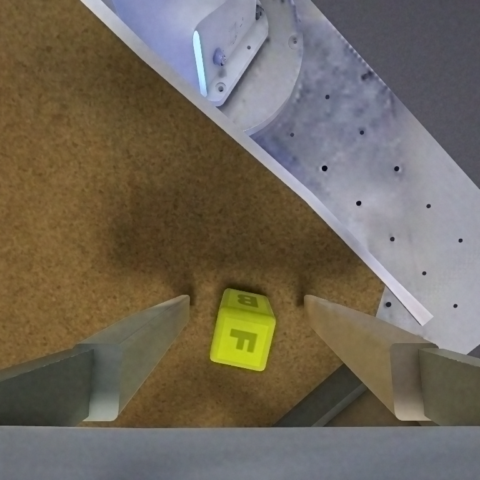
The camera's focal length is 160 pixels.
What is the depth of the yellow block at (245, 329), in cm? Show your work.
Physical size ~ 3.3 cm
Endpoints: (215, 323), (272, 335)
Size in the image = sqrt((272 - 215)**2 + (335 - 323)**2) = 58 px
Depth = focal length * physical size / size in the image = 160 * 3.3 / 58 = 9.1 cm
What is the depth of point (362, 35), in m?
1.039
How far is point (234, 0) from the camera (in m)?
0.198
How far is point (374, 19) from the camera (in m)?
1.032
